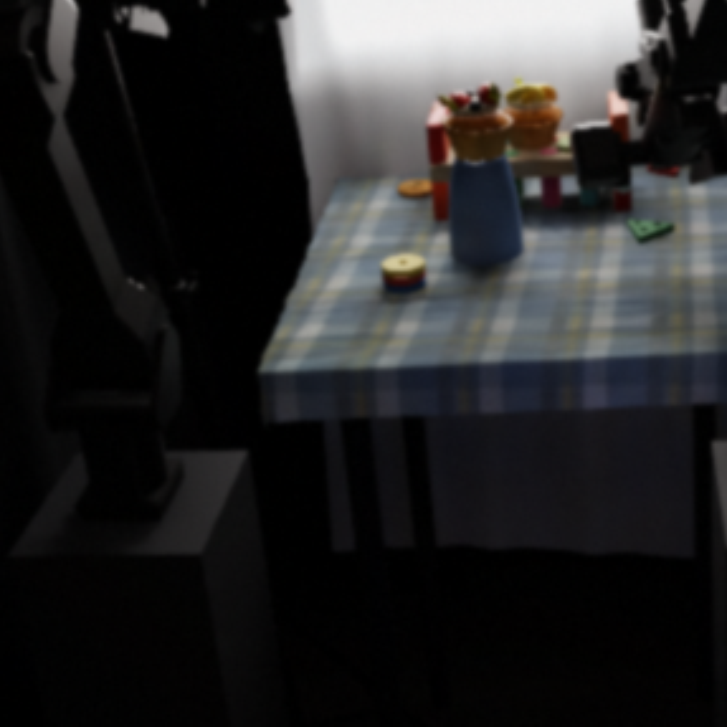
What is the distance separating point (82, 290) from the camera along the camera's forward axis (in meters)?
0.950

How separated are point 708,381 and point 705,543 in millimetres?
646

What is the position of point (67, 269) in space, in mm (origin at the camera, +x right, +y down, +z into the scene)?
(-197, -64, 937)

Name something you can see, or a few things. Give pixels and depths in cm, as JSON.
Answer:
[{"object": "strawberry cupcake", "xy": [469, 122], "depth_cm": 132.7}]

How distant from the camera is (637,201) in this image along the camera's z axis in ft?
4.934

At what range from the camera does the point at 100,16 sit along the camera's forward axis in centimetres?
116.5

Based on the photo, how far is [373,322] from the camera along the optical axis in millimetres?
1288

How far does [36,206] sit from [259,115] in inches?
36.74

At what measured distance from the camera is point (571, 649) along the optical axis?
2.011 m

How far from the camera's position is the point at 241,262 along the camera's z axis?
1892 millimetres

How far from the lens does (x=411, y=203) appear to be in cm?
157.0

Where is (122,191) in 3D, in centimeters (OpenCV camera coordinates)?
(-30.4, -22.0, 176.1)

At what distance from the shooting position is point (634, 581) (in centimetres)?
213.5

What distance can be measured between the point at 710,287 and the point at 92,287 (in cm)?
60.9
